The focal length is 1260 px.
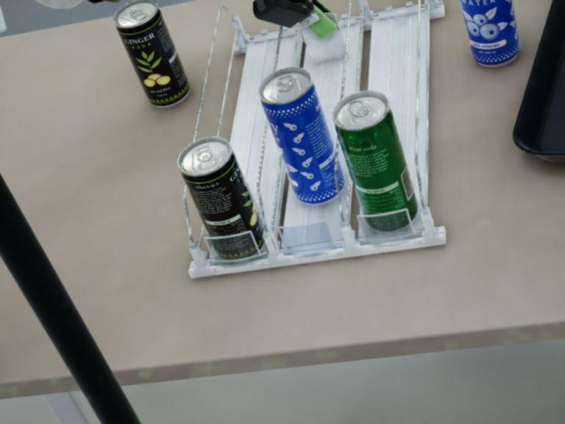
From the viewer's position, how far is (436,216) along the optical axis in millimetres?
1189

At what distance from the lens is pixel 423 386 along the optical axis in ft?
7.29

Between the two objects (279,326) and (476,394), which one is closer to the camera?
(279,326)

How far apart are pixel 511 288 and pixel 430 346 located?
8.7 cm

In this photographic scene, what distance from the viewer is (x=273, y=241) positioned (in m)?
1.17

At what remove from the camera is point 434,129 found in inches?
50.46

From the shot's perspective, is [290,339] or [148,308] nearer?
[290,339]

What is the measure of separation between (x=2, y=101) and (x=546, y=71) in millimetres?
666

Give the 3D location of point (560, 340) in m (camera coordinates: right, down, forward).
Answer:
(0.489, 0.225, 2.218)

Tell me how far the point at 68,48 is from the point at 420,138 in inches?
21.37

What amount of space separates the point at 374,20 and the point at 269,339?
465mm

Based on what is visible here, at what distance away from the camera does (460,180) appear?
1.22 m

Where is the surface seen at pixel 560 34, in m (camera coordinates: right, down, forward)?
(0.290, -0.186, 1.320)

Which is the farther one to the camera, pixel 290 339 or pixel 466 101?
pixel 466 101

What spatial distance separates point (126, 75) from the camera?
59.50 inches

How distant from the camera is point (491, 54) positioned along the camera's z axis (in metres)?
1.31

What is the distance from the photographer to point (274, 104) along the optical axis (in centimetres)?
114.6
